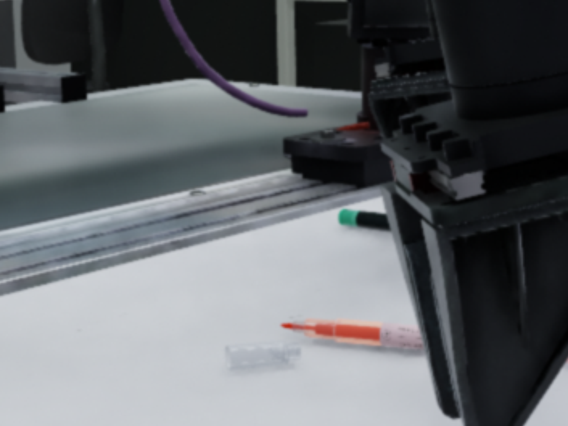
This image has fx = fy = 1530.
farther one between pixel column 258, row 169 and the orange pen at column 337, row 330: Pixel column 258, row 169
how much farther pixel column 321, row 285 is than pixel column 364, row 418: 19.8 cm
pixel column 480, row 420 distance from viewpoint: 48.5 cm
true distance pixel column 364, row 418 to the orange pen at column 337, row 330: 9.6 cm
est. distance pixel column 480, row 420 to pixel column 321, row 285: 29.4 cm
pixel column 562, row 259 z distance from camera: 47.6 cm
